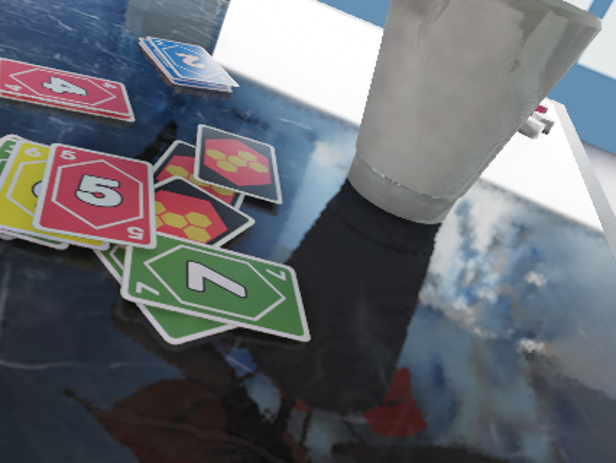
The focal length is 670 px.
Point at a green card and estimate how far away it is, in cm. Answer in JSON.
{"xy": [276, 311], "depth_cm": 30.9}
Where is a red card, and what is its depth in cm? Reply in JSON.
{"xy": [80, 188], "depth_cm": 33.4}
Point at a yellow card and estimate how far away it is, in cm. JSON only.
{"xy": [28, 164], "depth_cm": 34.2}
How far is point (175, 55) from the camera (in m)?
0.574
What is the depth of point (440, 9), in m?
0.385
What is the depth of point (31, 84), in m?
0.430
